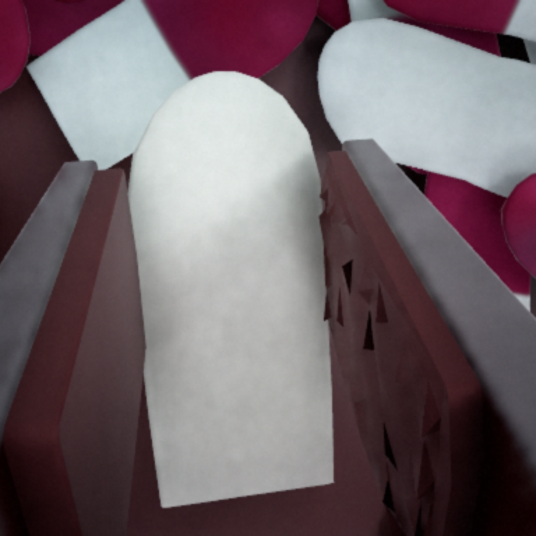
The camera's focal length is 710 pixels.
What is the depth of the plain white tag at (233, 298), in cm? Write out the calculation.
Actual size ~ 5.0 cm
Endpoints: (214, 71), (250, 495)
Size in pixels = sqrt((250 - 214)**2 + (495 - 71)**2) = 426 px
Distance = focal length * actual size / size in pixels = 710 * 5.0 / 426 = 8.3 cm
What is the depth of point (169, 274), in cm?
8.1
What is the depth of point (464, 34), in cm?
12.3
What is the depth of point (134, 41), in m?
0.12
